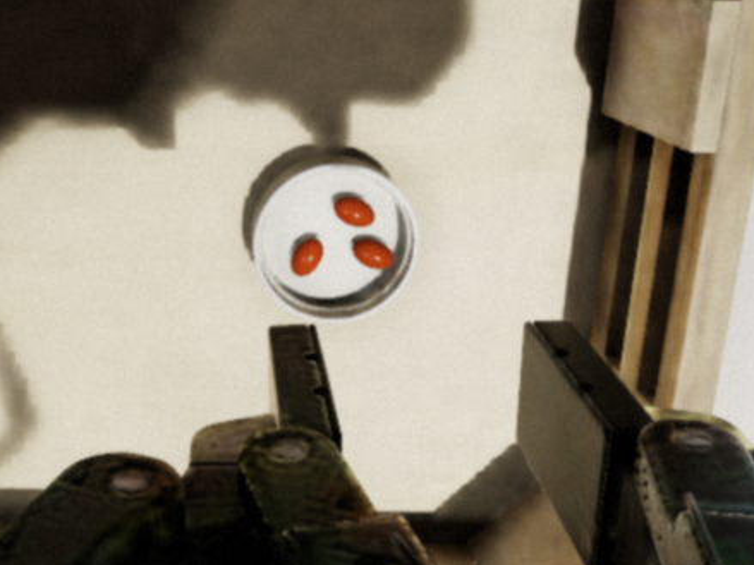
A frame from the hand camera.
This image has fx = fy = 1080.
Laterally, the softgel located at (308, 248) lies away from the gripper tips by 0.8 cm left.
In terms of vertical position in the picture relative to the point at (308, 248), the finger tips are further down.
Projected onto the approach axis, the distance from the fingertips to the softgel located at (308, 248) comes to 9.3 cm.
